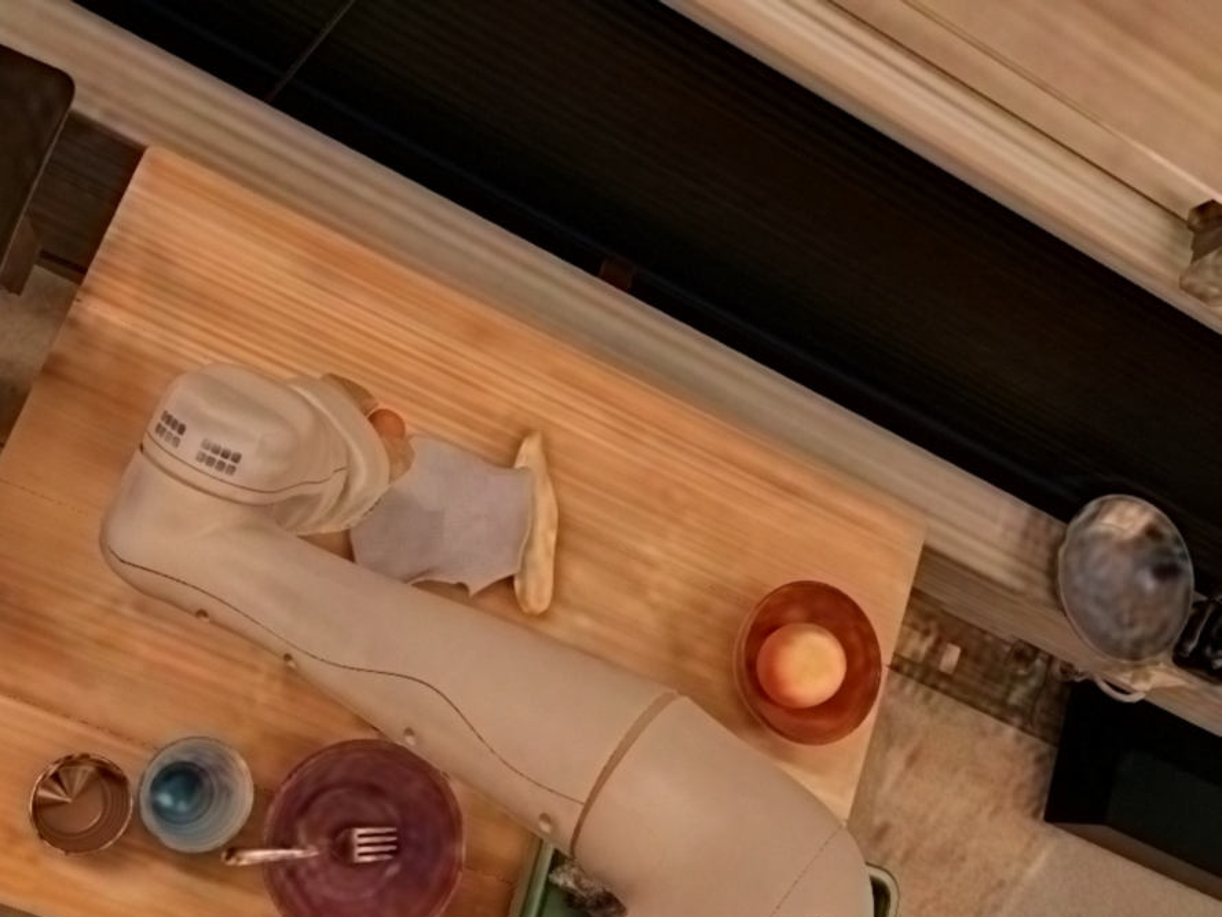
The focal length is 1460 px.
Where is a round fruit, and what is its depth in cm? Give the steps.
Location: (801, 675)
Edge pixels: (770, 696), (831, 634)
Size in pixels = sqrt((831 - 770)^2 + (696 - 634)^2) = 87 px
Real size ≈ 7.7 cm
Distance from the camera = focal length * real size / size in pixels = 1460 * 7.7 / 87 = 129.2 cm
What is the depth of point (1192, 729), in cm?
192.3
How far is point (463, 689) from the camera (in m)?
0.68
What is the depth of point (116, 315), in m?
1.16
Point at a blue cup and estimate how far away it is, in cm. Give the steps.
Location: (215, 806)
Edge pixels: (195, 736), (195, 852)
Size in pixels = 852 - 736 = 116 px
Real size ≈ 8.2 cm
Distance from the camera = focal length * real size / size in pixels = 1460 * 8.2 / 116 = 103.2 cm
